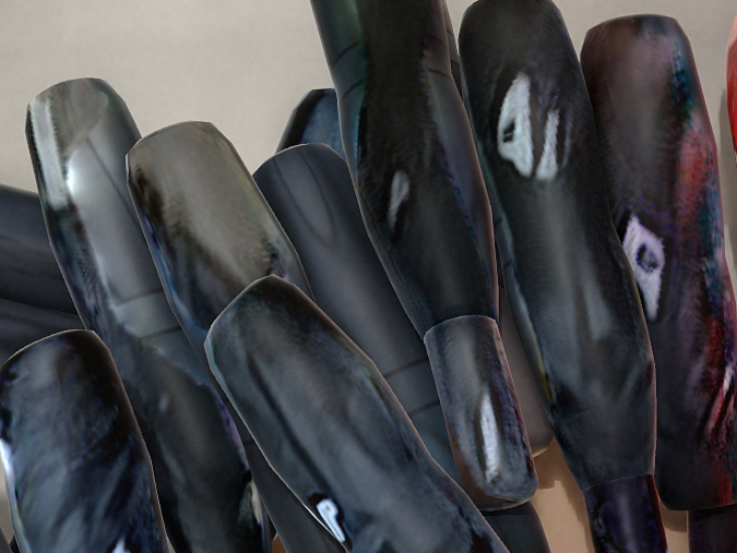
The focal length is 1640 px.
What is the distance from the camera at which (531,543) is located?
0.678 meters

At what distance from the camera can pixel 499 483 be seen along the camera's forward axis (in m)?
0.644

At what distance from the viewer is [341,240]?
0.704 m

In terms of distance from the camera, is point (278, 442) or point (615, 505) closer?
point (278, 442)

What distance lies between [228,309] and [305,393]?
1.85 inches

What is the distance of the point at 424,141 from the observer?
2.252 feet

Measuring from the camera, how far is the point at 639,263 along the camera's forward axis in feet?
2.344

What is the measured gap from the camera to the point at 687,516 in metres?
0.755

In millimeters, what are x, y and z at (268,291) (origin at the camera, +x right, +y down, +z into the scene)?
(-39, 6, 646)

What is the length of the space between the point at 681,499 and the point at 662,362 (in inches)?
2.50

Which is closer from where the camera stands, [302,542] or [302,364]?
[302,364]

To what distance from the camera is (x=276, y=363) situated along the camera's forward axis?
25.04 inches

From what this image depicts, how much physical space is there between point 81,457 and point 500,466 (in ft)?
0.532

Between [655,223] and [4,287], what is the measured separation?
0.977ft

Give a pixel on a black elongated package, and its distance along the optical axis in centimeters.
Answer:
(60, 529), 61.1 centimeters

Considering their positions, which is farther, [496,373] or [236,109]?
[236,109]

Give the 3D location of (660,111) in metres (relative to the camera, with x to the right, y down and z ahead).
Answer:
(0.126, -0.071, 0.707)

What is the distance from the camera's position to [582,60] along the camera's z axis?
0.729 m
